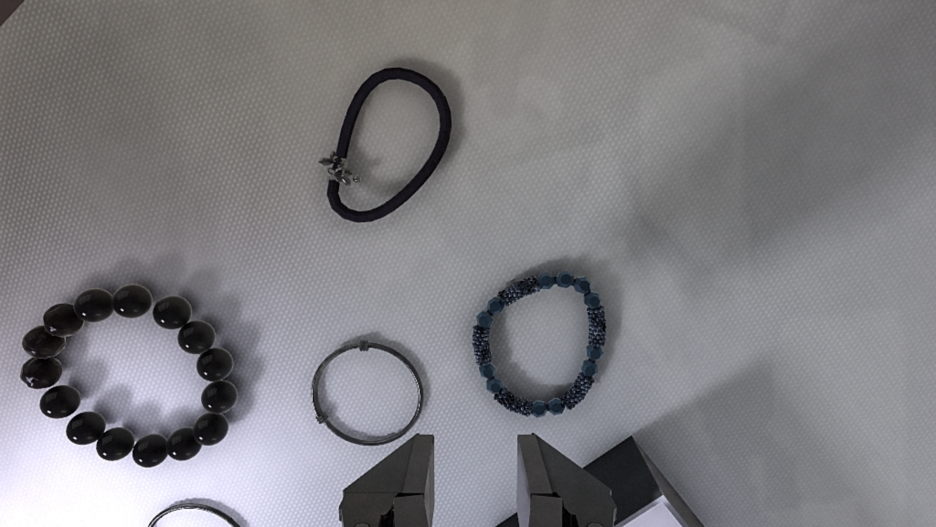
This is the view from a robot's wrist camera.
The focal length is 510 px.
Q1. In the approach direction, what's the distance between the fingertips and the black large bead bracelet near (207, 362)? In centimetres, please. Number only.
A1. 4.9

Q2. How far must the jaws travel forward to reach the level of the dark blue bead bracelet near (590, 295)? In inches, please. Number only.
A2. 1.9

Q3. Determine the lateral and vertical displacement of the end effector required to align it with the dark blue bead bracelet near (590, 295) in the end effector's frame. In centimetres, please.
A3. right 4.9 and up 5.3

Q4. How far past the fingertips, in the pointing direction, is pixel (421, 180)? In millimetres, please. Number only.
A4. 41

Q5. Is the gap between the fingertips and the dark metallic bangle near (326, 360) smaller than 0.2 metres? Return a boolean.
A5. true

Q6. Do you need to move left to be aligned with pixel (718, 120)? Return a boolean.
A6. false

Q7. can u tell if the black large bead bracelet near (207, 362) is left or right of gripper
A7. left

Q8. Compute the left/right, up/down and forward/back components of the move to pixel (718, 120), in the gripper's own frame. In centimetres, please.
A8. right 10.0, up 12.5 and forward 4.8

